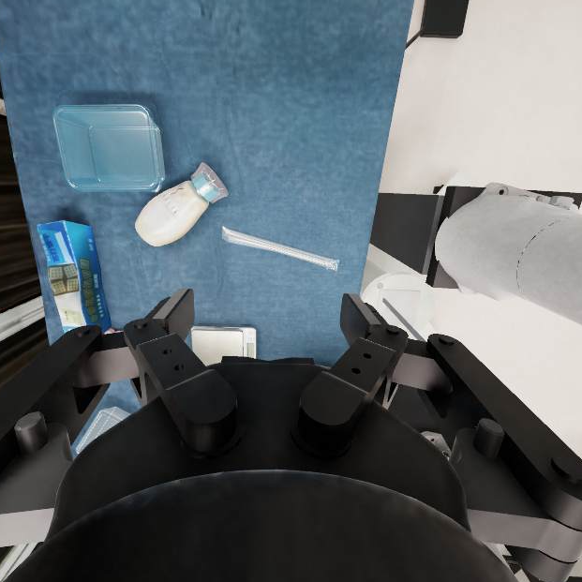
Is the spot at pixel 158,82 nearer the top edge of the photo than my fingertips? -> Yes
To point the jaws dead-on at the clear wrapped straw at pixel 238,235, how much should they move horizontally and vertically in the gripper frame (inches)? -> Left by 2.1 inches; down by 0.6 inches
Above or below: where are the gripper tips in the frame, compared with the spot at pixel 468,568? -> Above
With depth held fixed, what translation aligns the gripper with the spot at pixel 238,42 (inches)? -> Left by 1.7 inches; up by 10.4 inches
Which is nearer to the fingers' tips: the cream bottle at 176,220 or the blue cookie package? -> The cream bottle
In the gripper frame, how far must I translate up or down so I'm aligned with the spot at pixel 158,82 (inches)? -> Up by 8.5 inches
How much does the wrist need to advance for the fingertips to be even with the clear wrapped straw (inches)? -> 11.8 inches
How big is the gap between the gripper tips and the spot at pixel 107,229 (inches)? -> 16.8 inches
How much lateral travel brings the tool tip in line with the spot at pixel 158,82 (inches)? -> Left by 6.5 inches
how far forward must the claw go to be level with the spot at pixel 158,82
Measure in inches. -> 12.5 inches
